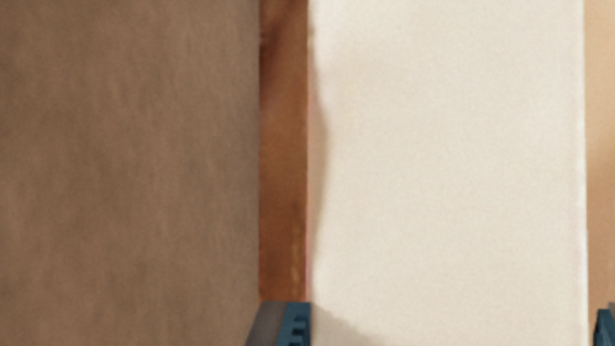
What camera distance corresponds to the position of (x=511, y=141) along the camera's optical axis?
0.13 m

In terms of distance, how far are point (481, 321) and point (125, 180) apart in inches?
5.90

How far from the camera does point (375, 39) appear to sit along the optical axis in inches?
5.63

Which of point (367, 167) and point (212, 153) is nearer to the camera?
point (367, 167)

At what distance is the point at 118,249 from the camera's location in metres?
0.25

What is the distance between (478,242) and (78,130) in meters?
0.14

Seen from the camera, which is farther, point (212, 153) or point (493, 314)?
point (212, 153)

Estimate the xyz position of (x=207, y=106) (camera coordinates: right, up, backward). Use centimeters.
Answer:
(-3.9, 2.6, -32.2)

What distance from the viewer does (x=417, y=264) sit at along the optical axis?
0.14m

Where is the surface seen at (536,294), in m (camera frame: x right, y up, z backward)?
(0.039, -0.021, -0.131)

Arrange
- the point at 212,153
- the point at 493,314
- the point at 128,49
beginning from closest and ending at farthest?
the point at 493,314 < the point at 128,49 < the point at 212,153

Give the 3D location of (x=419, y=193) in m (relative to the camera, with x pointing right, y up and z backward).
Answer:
(0.020, -0.004, -0.138)

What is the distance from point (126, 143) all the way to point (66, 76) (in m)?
0.04

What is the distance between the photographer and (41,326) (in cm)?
20.7

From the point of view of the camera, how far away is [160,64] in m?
0.28

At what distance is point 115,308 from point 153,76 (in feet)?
0.27

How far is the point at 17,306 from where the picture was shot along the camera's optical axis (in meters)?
0.20

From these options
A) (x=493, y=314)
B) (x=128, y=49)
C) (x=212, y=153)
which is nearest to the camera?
(x=493, y=314)

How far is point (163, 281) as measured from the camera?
273mm

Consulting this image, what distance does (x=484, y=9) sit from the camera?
138 mm

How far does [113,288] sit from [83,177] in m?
0.04

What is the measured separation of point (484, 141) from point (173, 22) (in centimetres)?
18.8
